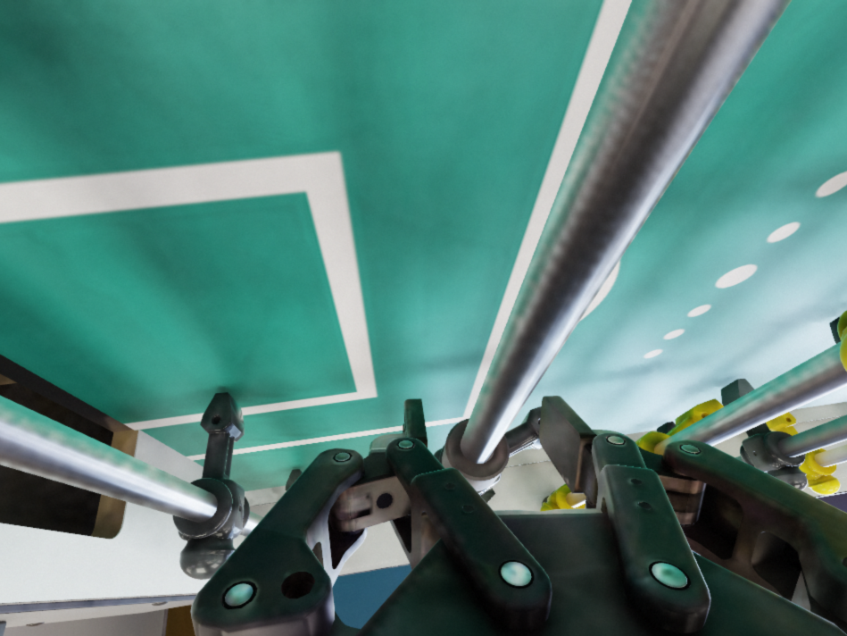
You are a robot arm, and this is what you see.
How much farther forward along the tool axis is the spot at (x=809, y=192) than the fingertips?
1. 4.4 centimetres
2. 0.9 centimetres
3. 1.5 centimetres
4. 2.6 centimetres

1

lateral/vertical alignment correction for the spot at (x=809, y=192)
1. 15.5 centimetres left and 9.1 centimetres down
2. 15.5 centimetres right and 9.1 centimetres down
3. 15.5 centimetres right and 9.1 centimetres up
4. 15.5 centimetres left and 9.1 centimetres up

3

